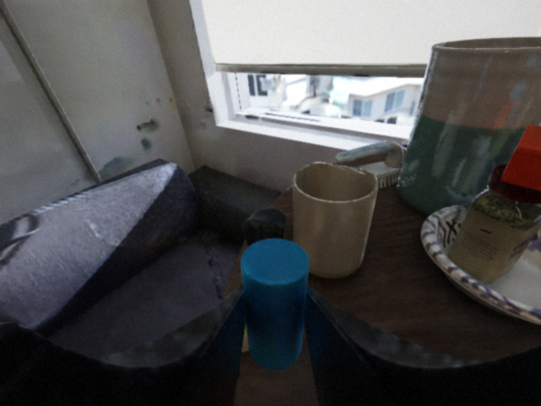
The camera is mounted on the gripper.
The segment joining the surface at [283, 223] and the blue cylinder block at [267, 274] has a length of 0.174m.
distance from the beige mug at [327, 238] to the surface at [428, 118] is roughly 0.198m
The estimated distance from the seasoning shaker at [484, 254] to the surface at [286, 258] is 0.229m.
The z-distance from the camera to the beige mug at [327, 238] is 0.229m.
In this photo, of the surface at [307, 299] and the surface at [428, 118], the one closer to the camera is the surface at [307, 299].
Between the seasoning shaker at [484, 254] and the blue cylinder block at [267, 274], the one more in the foreground is the blue cylinder block.
The image puts the surface at [283, 223] at a depth of 0.271m.
The camera's distance to the surface at [417, 264] is greater than its distance to the surface at [286, 258] by 0.168m.
